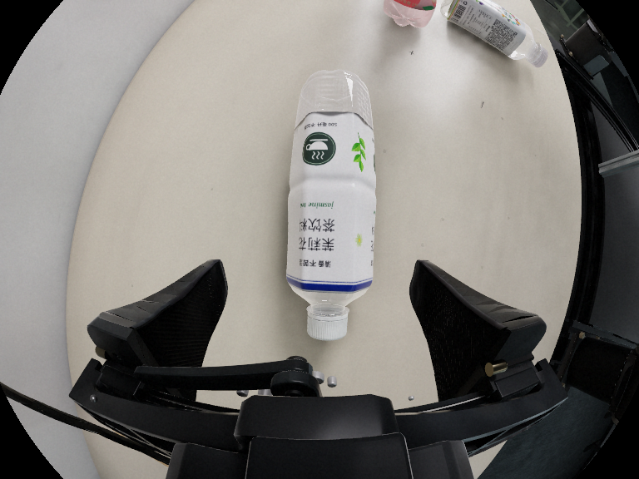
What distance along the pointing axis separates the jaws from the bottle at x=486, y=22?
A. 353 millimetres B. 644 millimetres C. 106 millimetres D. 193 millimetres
D. 193 millimetres
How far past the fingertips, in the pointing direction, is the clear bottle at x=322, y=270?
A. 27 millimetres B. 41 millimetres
A. 27 millimetres
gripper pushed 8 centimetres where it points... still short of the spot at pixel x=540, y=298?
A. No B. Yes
A. No
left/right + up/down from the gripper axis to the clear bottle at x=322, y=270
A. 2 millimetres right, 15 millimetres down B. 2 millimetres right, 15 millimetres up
A. 2 millimetres right, 15 millimetres down
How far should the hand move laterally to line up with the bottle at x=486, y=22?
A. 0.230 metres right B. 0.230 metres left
A. 0.230 metres right
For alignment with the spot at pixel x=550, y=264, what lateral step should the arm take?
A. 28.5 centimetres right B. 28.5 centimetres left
A. 28.5 centimetres right
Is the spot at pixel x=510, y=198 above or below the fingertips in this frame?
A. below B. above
B. above
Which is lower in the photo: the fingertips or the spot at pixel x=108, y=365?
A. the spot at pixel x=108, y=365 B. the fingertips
A. the spot at pixel x=108, y=365
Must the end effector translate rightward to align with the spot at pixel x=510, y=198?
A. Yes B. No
A. Yes
